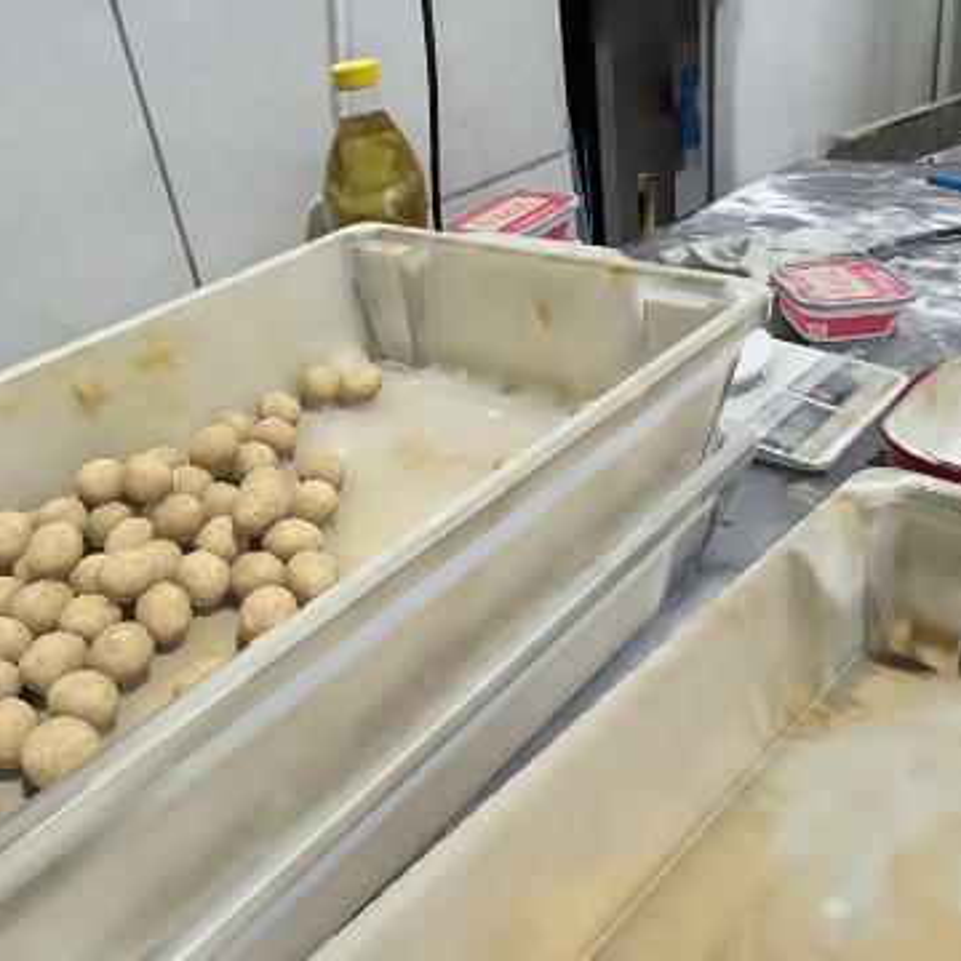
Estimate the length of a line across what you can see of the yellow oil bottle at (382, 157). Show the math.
Actual span ≈ 6.8 cm
Edges: (326, 159), (416, 156)
Apparent span = √((416 − 326)² + (159 − 156)²) = 90 px
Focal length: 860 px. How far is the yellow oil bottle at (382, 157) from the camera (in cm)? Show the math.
Depth = focal length × actual span ÷ apparent span = 860 × 6.8 ÷ 90 = 65.0 cm
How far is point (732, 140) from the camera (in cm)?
115.9
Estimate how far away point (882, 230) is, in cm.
93.9
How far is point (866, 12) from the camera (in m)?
1.33
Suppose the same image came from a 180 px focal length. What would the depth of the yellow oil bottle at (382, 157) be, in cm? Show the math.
Depth = focal length × actual span ÷ apparent span = 180 × 6.8 ÷ 90 = 13.6 cm
